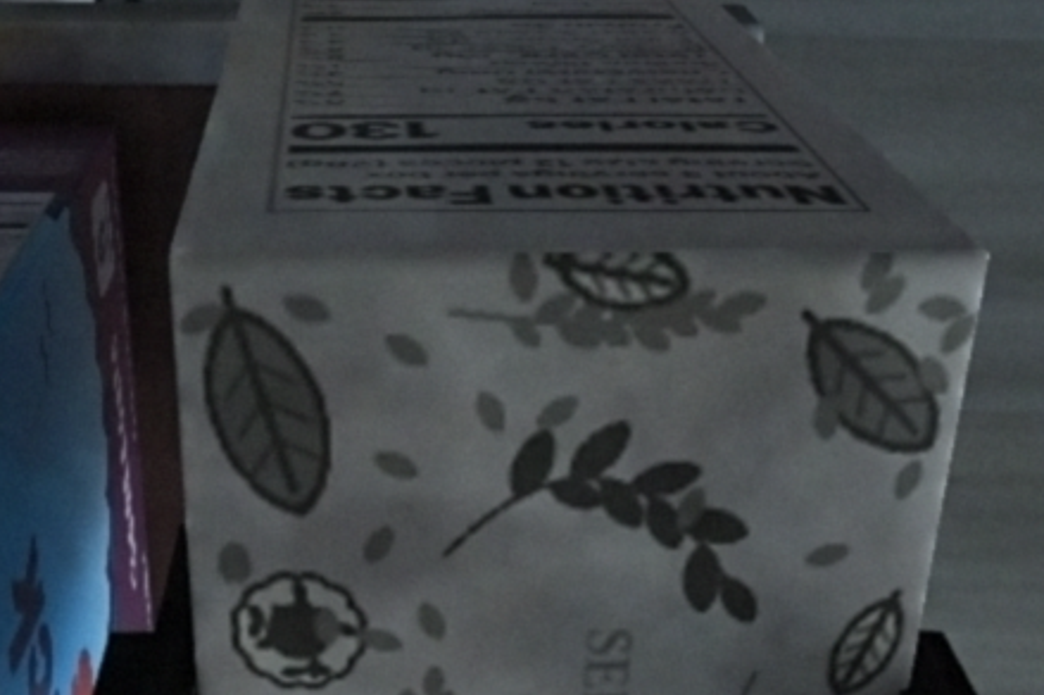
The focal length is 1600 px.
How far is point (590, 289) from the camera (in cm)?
13.0
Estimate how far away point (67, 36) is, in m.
0.30
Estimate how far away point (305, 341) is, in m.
0.13
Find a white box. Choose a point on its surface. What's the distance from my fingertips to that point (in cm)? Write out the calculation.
Where the fingertips would meet: pixel (513, 609), depth ≈ 19.1 cm
White box: pixel (636, 577), depth ≈ 14.2 cm
Forward = object depth - fingertip depth = 14.2 - 19.1 = -4.9 cm
Right of the fingertips ≈ 0.7 cm
Down from the fingertips ≈ -0.7 cm
Straight-line distance = √(forward² + right² + down²) = √((-4.9)² + 0.7² + (-0.7)²) = 5.0 cm
